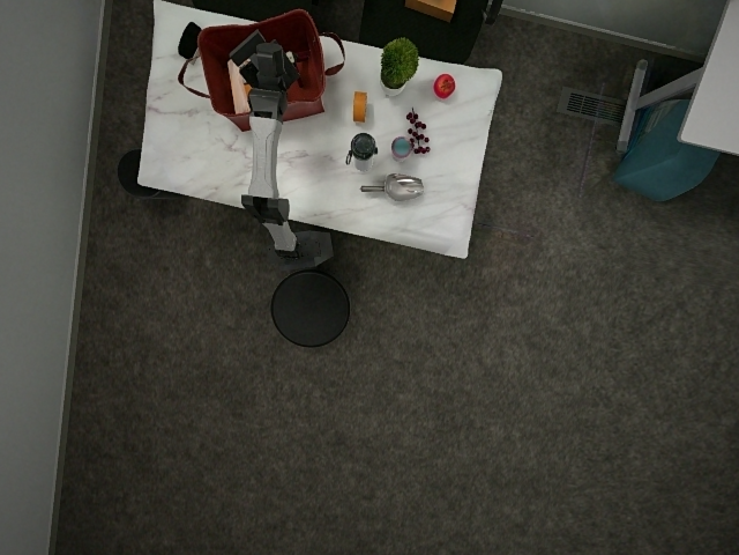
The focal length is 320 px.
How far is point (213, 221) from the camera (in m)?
1.935
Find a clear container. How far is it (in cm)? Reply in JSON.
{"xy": [364, 145], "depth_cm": 100.0}
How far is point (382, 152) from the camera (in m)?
1.204
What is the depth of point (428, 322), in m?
2.029
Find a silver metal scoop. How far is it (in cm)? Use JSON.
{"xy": [401, 186], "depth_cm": 121.7}
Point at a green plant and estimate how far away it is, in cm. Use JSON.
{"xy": [403, 65], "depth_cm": 97.2}
